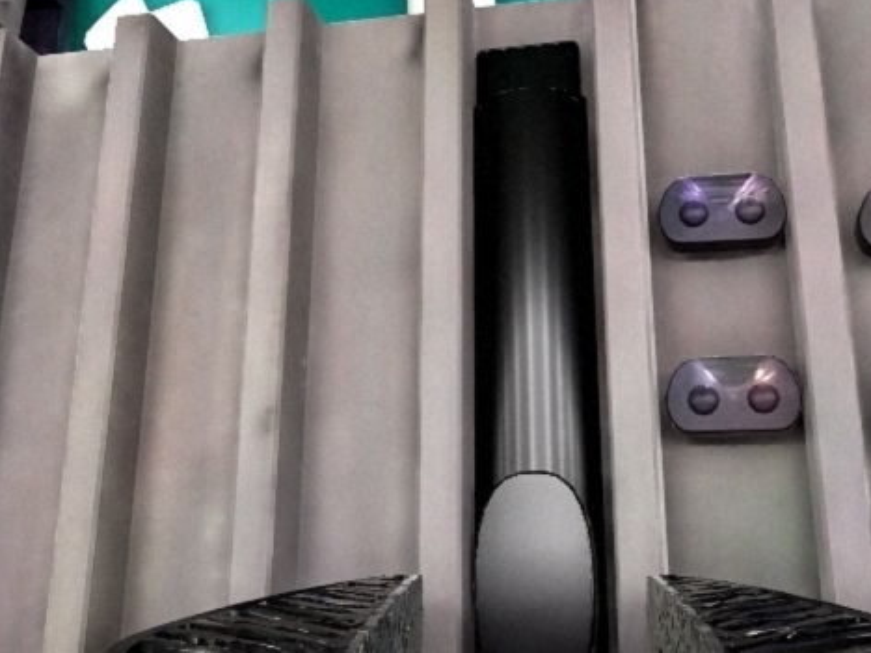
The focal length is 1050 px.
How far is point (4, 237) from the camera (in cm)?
21.3
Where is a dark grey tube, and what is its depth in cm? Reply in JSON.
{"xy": [529, 613], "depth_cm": 16.8}
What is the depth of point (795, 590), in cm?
17.0
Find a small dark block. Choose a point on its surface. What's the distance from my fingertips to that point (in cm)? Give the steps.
Where the fingertips would meet: at (535, 606), depth ≈ 15.9 cm
Small dark block: at (710, 205), depth ≈ 18.6 cm
Ahead = object depth - fingertip depth = 18.6 - 15.9 = 2.7 cm
Right of the fingertips ≈ 3.1 cm
Down from the fingertips ≈ -6.3 cm
Straight-line distance = sqrt(ahead^2 + right^2 + down^2) = sqrt(2.7^2 + 3.1^2 + (-6.3)^2) = 7.5 cm
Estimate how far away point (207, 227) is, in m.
0.21
